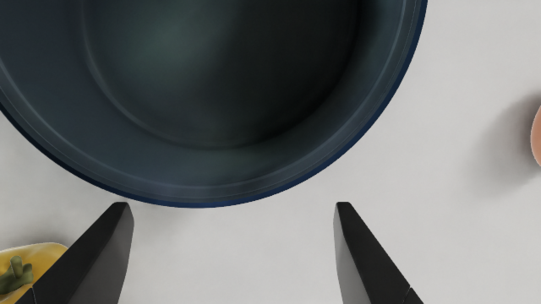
distance camera the point at (83, 47)
Measure in centimetres. The depth of the point at (83, 47) is 23.5 cm.
Can you see whether the point at (385, 101) or the point at (484, 9) is farther from the camera? Of the point at (385, 101) and the point at (484, 9), the camera is farther from the point at (484, 9).
Now find how far the point at (151, 124) is from the point at (385, 101). Measure in centimetres. The distance of the point at (385, 101) from the point at (151, 124) is about 14.0 cm.
Straight-line distance, the point at (538, 272) to the point at (484, 9)? Measure in centimetres. The estimated distance from the point at (484, 9) to the point at (538, 272) is 16.5 cm.
Camera-to-point at (399, 203) range? Measure in centimetres. The point at (399, 203) sits 25.9 cm from the camera.
The point at (151, 124) is how far from the camera? Measure in centimetres. The photo places the point at (151, 124) at a depth of 24.5 cm.
Let me know the depth of the point at (372, 140). Measure in centimetres. Relative to the camera, the point at (372, 140) sits at a depth of 25.1 cm.
In this picture, how far from the camera is the point at (538, 272)? Measure in centimetres. The z-distance from the camera to the point at (538, 272) is 26.8 cm.
